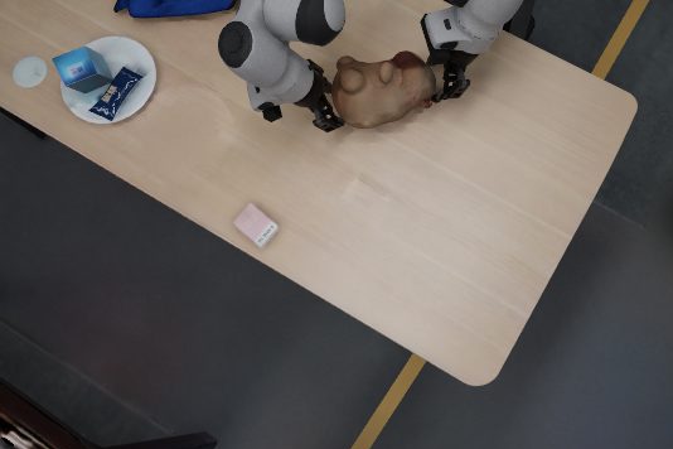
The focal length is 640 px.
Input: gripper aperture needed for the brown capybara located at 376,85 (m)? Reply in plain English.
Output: The real width of the brown capybara located at 376,85 is roughly 0.12 meters.
